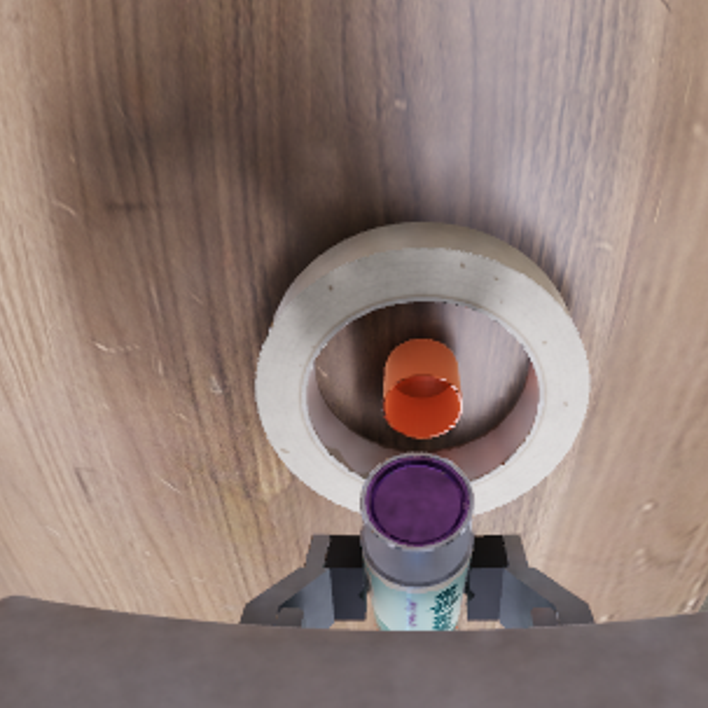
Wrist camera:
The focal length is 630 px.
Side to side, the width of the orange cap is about 1.0 inches.
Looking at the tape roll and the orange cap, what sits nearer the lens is the tape roll.
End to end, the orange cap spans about 1.4 inches.
